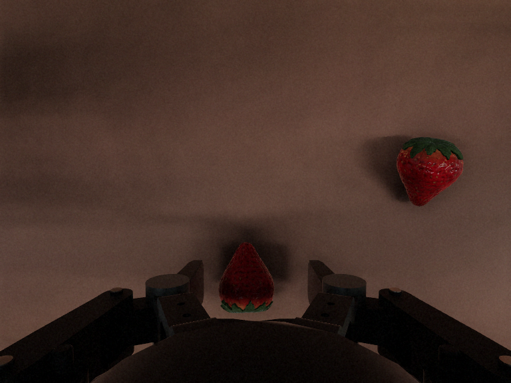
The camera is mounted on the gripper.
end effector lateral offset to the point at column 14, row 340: Left by 151 millimetres
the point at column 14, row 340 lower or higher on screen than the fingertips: Lower
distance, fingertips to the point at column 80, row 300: 111 millimetres
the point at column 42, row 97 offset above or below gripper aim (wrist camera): Up by 105 millimetres
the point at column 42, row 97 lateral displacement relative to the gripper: Left by 127 millimetres
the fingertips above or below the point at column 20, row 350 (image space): Above
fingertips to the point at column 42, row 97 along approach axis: 15 millimetres
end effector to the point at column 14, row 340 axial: 14 millimetres
